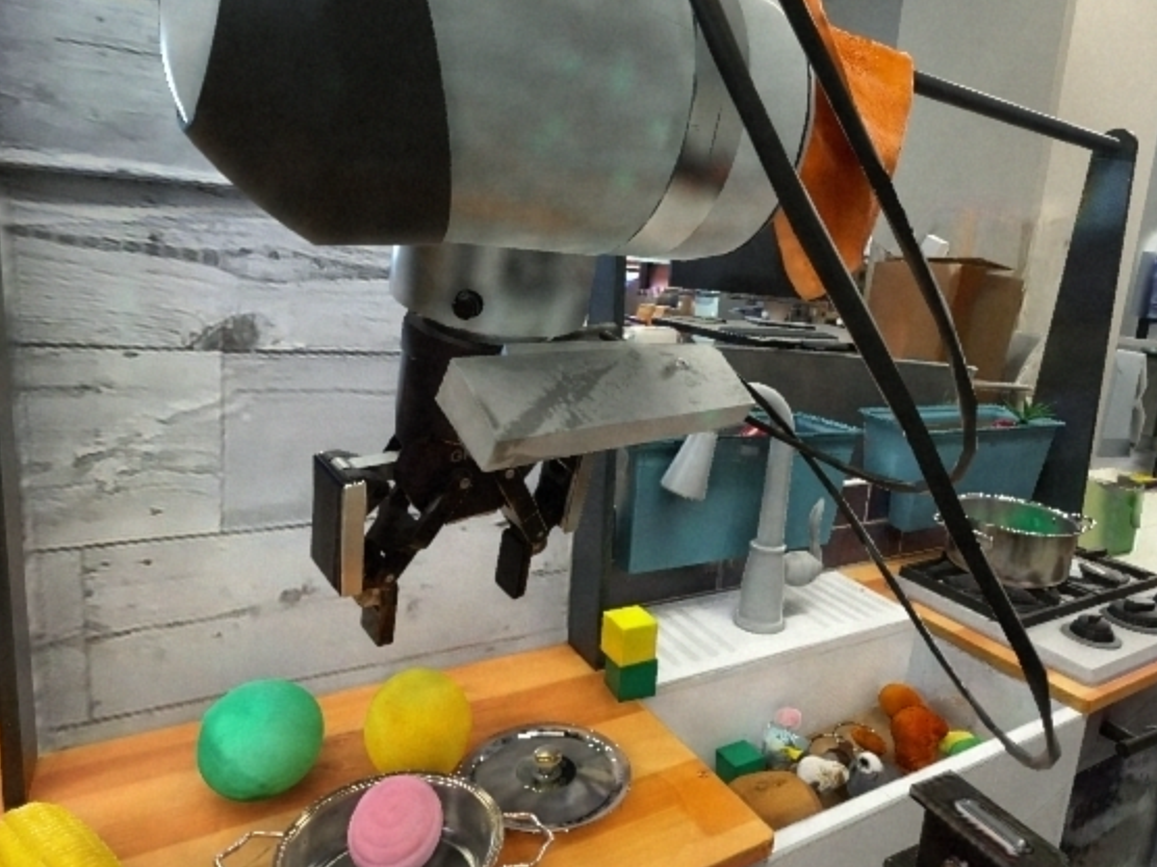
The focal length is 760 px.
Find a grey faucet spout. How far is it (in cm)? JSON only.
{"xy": [775, 529], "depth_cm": 65.6}
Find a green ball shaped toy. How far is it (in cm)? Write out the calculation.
Location: (286, 728)
Opposite edges: (260, 680), (260, 800)
Size in pixels = 800 − 680 = 120 px
True size ≈ 6.0 cm
Depth = focal length × true size / size in pixels = 760 × 6.0 / 120 = 38.0 cm
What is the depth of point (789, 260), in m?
0.647
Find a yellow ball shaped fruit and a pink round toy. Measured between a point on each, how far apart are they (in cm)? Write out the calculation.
Yellow ball shaped fruit: pixel (406, 734), depth ≈ 40.6 cm
Pink round toy: pixel (402, 847), depth ≈ 33.9 cm
Offset in the image plane ≈ 3.2 cm
Depth offset = 40.6 − 33.9 = 6.7 cm
Total distance = √(offset in the image plane² + depth offset²) = √(3.2² + 6.7²) = 7.4 cm
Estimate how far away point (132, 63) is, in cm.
39.0
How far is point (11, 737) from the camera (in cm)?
38.2
